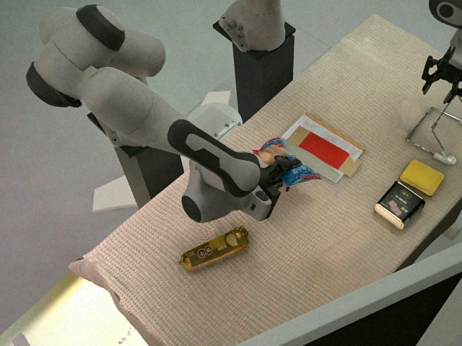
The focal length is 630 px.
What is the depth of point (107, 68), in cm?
117.7
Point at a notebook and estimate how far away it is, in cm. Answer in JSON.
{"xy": [316, 166], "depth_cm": 171.5}
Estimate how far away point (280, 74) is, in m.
2.07
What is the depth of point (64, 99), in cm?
119.4
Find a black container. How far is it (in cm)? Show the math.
Position in the image: (398, 213)
Edge pixels: (386, 219), (412, 191)
Span in pixels = √((412 - 386)² + (219 - 191)²) = 38 px
Real span ≈ 9.8 cm
Distance = focal length · real span / span in pixels = 630 · 9.8 / 38 = 162.5 cm
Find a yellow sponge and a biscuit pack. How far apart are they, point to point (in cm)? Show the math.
Yellow sponge: at (426, 174), depth ≈ 165.4 cm
Biscuit pack: at (203, 254), depth ≈ 155.3 cm
Difference in the image plane ≈ 61.3 cm
Depth difference = 165.4 - 155.3 = 10.1 cm
Distance = √(difference in the image plane² + depth difference²) = √(61.3² + 10.1²) = 62.1 cm
